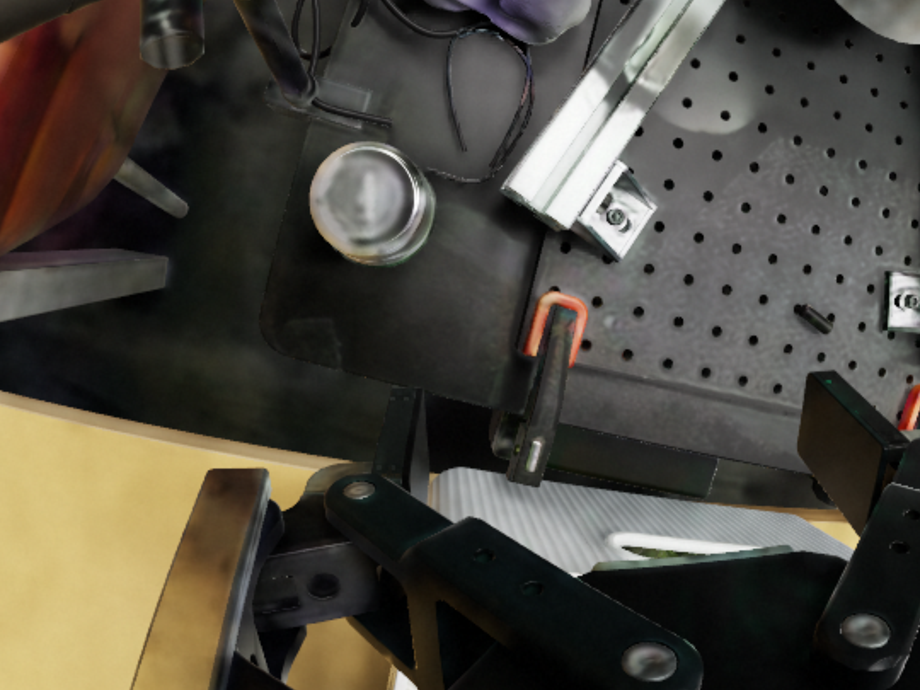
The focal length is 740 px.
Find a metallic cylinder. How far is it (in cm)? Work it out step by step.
Pixel: (385, 186)
Endpoints: (332, 245), (413, 163)
Size in pixels = √((413 − 332)² + (245 − 163)²) = 115 px
Real size ≈ 5.1 cm
Depth = focal length × real size / size in pixels = 740 × 5.1 / 115 = 32.8 cm
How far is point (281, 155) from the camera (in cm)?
113.1
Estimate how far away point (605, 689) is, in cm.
6.8
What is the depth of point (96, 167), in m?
0.65
